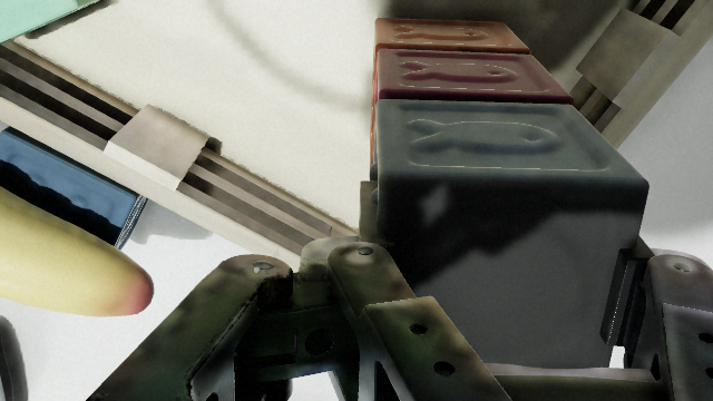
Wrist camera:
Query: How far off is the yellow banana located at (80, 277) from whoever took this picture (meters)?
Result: 0.239 meters
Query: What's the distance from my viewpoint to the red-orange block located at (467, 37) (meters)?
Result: 0.244 meters
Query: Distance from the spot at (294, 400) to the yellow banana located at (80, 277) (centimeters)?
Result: 16.7 centimeters
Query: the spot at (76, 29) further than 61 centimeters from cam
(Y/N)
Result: N
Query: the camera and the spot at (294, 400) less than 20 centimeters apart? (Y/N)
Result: N
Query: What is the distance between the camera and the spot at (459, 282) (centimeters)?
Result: 14.0 centimeters
